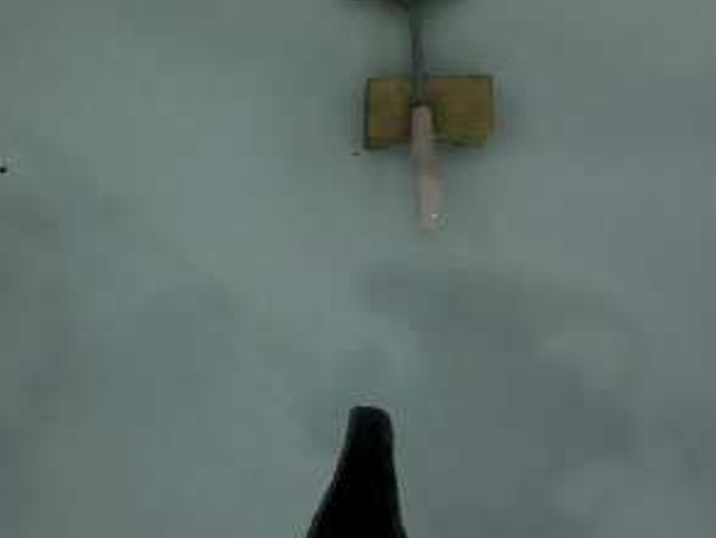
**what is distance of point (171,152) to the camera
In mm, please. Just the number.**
332

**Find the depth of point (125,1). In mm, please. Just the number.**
336

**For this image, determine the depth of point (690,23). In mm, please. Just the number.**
349

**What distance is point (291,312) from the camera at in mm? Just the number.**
330

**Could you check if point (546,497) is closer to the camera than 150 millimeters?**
nope

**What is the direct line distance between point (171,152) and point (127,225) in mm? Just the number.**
46

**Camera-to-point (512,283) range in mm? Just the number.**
336

